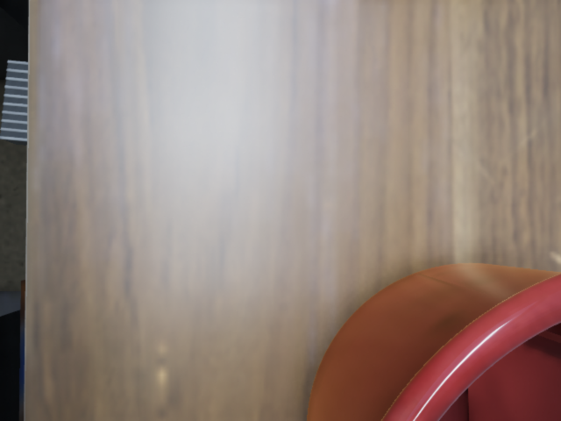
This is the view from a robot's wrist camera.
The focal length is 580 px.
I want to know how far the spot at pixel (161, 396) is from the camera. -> Its depth is about 14.6 cm.
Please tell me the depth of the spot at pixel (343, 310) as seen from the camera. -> Around 14.9 cm.
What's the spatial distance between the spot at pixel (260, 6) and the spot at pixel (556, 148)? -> Looks like 8.5 cm.
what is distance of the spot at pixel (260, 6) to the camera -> 15.1 cm from the camera.
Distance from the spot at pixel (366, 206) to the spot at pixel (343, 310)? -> About 2.7 cm.
